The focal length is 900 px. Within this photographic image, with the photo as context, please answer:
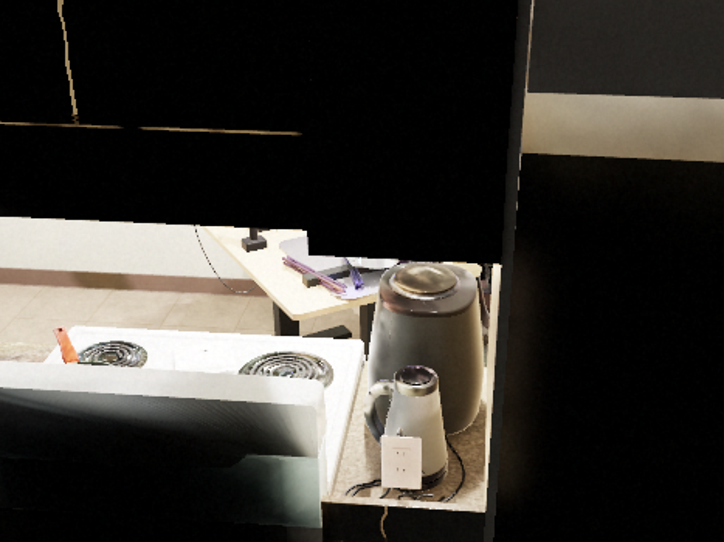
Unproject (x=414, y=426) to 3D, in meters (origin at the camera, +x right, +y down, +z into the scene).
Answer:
(0.106, 0.311, 1.787)

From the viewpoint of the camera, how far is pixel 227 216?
144.3 centimetres

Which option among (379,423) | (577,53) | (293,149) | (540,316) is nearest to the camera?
(577,53)

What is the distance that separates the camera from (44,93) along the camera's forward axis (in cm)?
139.1

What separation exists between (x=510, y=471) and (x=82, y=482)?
2.676 ft

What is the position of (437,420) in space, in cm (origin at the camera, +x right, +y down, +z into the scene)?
(15.4, 30.2, 181.0)

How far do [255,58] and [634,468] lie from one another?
0.956 meters

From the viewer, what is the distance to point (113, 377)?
5.510 ft

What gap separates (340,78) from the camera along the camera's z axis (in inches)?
51.94

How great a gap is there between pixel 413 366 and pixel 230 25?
0.812m

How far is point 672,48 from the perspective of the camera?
1238 mm

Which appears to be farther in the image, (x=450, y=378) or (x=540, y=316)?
(x=450, y=378)

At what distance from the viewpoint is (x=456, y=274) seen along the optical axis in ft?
6.604

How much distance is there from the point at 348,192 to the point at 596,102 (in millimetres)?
494

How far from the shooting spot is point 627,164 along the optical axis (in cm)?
133.1

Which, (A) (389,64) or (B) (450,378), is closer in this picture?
(A) (389,64)

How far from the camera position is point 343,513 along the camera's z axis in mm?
1686
